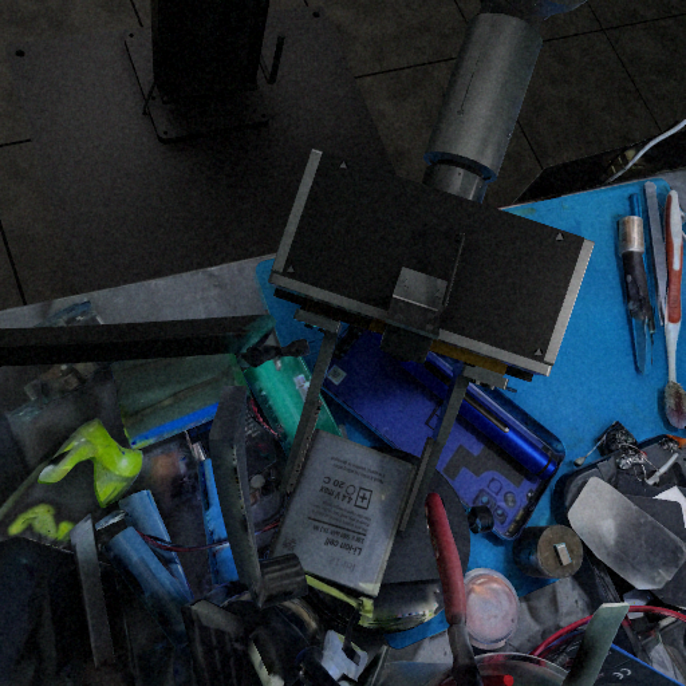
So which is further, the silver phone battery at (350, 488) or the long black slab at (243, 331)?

the silver phone battery

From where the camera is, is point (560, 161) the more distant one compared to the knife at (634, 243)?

yes

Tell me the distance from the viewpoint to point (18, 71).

959 millimeters

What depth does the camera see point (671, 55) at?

1768 millimeters

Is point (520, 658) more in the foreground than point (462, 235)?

yes

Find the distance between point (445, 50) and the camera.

1590 millimeters

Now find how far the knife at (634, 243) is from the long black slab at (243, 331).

349 millimeters

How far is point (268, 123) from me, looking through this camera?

1029 millimeters

